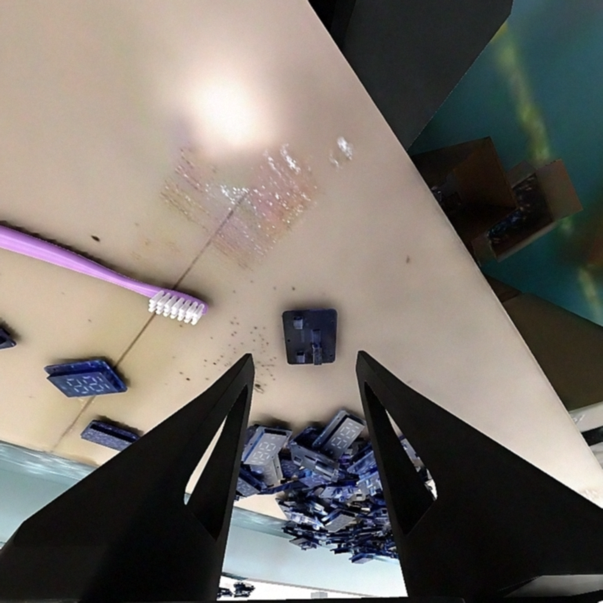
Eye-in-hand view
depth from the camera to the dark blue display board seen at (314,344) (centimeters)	13.2
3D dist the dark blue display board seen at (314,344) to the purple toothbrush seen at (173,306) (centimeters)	8.3
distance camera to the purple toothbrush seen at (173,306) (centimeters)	10.4
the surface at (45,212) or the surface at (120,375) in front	surface at (45,212)
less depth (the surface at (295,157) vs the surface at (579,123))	surface at (295,157)
